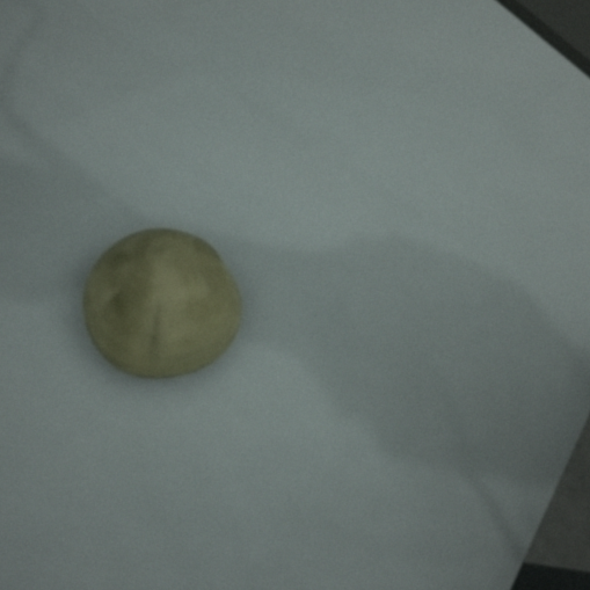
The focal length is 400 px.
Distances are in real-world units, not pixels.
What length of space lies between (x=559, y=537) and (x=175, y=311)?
4.404ft

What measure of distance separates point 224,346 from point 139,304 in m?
0.040

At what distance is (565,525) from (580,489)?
12.6 cm

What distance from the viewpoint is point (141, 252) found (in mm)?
133

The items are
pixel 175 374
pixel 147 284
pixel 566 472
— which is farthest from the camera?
pixel 566 472

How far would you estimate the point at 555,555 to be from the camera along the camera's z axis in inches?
41.76

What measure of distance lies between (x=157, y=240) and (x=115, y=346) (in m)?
0.040

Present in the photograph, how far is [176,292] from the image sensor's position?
0.134 metres

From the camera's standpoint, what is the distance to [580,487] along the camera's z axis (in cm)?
118.4

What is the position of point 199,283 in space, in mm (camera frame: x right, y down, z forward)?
(-35, -4, 138)

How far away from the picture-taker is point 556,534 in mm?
1089

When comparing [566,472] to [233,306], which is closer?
[233,306]

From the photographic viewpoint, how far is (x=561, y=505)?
1.134m

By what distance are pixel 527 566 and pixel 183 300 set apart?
9.72 inches

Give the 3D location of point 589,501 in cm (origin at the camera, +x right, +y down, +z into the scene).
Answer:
(80.0, 57.3, 117.3)

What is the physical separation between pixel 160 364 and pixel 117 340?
0.018 meters

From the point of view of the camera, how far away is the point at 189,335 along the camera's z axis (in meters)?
0.141

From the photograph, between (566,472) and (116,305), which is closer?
(116,305)

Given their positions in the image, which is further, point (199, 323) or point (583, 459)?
point (583, 459)

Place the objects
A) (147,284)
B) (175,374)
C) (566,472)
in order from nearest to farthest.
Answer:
1. (147,284)
2. (175,374)
3. (566,472)

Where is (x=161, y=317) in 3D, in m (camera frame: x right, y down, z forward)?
(-0.048, 0.007, 0.135)

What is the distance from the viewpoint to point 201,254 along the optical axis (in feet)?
0.471

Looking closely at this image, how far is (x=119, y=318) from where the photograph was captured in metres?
0.134
